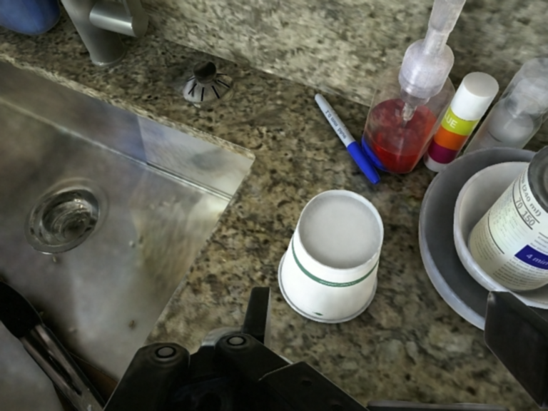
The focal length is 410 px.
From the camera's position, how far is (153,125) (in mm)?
525

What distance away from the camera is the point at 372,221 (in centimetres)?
29.5

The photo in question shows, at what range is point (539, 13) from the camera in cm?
31.2

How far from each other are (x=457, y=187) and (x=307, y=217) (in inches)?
6.85

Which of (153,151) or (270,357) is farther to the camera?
(153,151)

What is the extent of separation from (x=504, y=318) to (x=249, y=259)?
0.275 m

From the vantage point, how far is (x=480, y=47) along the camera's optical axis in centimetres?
35.6

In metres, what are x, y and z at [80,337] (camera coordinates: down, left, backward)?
(0.172, 0.253, -0.530)

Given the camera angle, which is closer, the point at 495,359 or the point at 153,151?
the point at 495,359

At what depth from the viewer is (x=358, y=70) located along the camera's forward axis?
440 mm

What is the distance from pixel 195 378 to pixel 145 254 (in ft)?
1.665

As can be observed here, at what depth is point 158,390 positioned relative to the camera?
0.089 meters

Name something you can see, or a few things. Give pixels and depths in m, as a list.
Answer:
- white cup (337, 292): 0.308 m
- utensil (26, 319): 0.500 m
- small striped cylinder (435, 157): 0.414 m
- small striped cone (216, 82): 0.481 m

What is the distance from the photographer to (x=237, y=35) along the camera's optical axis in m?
0.476

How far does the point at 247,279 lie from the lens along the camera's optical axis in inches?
15.10

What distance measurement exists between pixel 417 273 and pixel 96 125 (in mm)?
502

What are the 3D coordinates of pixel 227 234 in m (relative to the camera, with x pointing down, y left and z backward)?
(0.029, 0.047, -0.406)

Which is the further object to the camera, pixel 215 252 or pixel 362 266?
pixel 215 252
